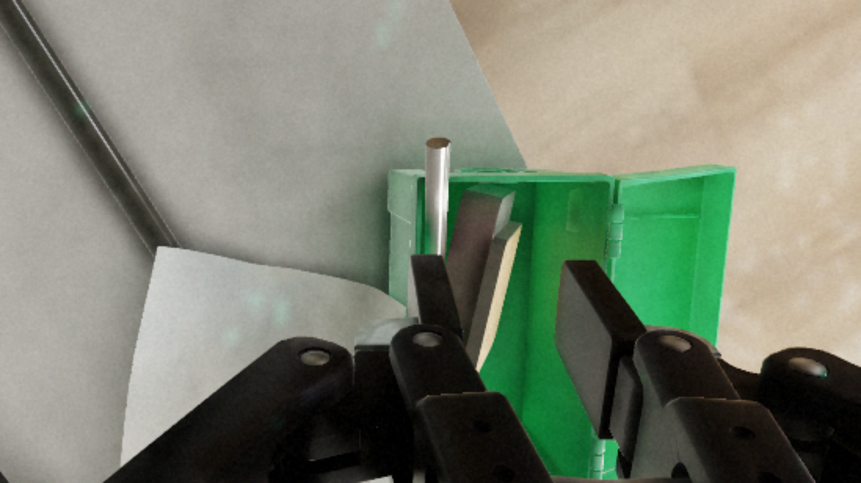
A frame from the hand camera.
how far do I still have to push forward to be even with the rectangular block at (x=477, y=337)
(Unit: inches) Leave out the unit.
4
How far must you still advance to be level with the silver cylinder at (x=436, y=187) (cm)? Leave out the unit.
10
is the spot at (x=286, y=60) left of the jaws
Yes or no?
Yes.
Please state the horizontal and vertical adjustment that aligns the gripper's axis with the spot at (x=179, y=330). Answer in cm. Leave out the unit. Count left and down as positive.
(11, 8)
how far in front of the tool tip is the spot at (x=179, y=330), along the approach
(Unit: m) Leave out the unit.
0.13
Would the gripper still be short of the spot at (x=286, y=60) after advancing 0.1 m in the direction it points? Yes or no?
Yes.
